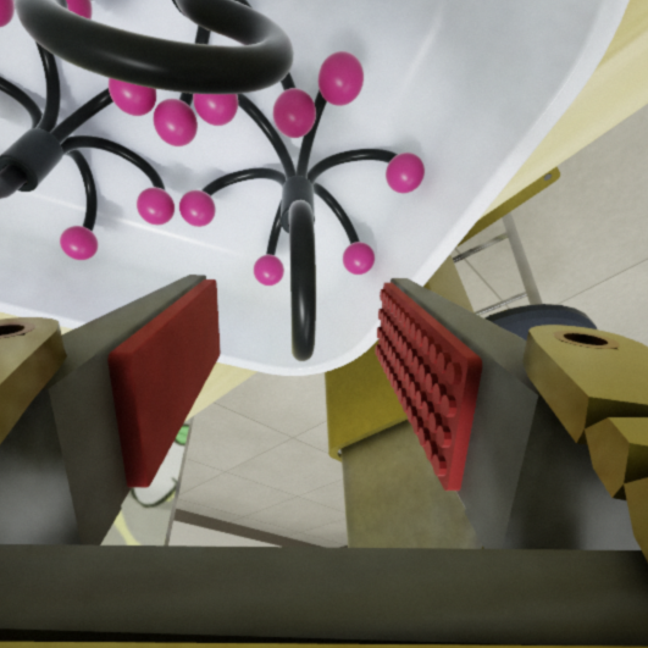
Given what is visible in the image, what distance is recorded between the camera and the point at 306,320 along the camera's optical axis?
129 mm

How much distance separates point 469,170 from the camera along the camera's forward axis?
18.0 cm

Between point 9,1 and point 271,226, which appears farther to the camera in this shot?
point 271,226

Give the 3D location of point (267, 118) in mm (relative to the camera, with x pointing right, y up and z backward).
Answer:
(-31, 110, -217)

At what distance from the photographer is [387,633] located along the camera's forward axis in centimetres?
1.8

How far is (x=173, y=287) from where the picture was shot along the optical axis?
8.7 cm

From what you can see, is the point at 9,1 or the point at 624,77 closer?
the point at 9,1

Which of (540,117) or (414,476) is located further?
(414,476)

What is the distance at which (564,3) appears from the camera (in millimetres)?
142

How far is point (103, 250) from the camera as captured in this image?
251 mm

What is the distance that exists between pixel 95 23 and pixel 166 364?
65mm

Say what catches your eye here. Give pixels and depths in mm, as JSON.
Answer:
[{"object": "black hook", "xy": [341, 92], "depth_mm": 168}]

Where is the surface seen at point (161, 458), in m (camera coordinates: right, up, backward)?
(-0.026, -0.022, -0.061)

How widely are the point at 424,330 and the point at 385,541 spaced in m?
0.27

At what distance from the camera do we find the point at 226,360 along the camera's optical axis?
0.25 m

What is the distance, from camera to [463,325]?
0.213 feet

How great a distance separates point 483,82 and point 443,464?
0.18m

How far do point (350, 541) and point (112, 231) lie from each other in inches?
11.39
